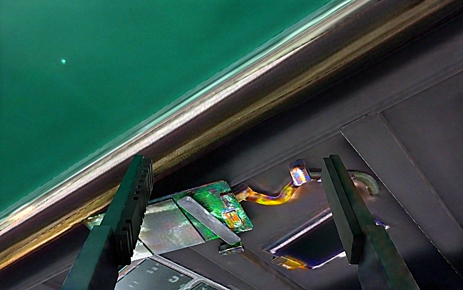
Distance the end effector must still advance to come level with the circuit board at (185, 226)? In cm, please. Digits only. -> 6.6
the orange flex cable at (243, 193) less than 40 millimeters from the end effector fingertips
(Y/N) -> N
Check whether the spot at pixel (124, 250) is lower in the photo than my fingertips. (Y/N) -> Y
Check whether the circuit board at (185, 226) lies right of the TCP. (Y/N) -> N
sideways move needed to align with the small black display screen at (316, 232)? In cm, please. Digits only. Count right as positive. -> +5.5
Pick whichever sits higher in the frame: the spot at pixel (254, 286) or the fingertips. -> the fingertips
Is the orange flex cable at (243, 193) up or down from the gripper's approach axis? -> down
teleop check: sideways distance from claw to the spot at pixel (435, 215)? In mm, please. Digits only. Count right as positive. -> +128
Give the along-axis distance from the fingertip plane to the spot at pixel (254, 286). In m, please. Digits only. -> 0.103
